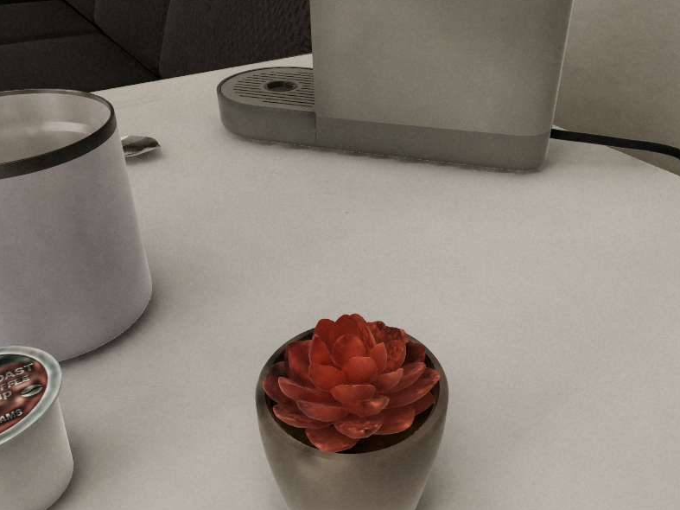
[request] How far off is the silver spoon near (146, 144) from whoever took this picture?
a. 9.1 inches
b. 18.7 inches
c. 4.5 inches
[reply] b.
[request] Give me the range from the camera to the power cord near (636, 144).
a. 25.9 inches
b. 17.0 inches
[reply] b.
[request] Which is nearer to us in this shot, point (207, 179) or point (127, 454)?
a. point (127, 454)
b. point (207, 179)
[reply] a.
